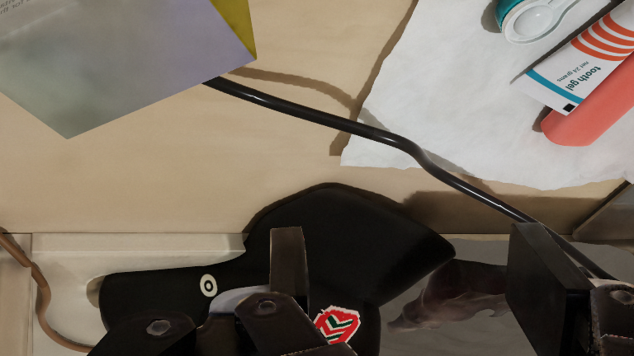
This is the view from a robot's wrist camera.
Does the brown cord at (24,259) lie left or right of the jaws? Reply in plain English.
From the hand's current position, the brown cord at (24,259) is to the left.

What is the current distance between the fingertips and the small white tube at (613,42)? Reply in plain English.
The gap from the gripper tips to the small white tube at (613,42) is around 23.7cm.

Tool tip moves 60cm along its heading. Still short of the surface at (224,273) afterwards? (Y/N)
N

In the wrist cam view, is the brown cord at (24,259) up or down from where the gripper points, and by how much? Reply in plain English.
In the end effector's frame, the brown cord at (24,259)'s up/down displacement from the approach line is 11.1cm down.

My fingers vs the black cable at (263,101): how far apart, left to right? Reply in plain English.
Seen from the wrist camera, the black cable at (263,101) is offset from the fingertips by 4.0cm left.

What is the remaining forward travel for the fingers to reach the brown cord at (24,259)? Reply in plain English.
Moving straight along its axis, the tool tip reaches the level of the brown cord at (24,259) after 24.1cm.

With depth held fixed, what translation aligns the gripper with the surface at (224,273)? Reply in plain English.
Before approaching the surface at (224,273), the arm must first move 7.7cm left and 14.6cm down.

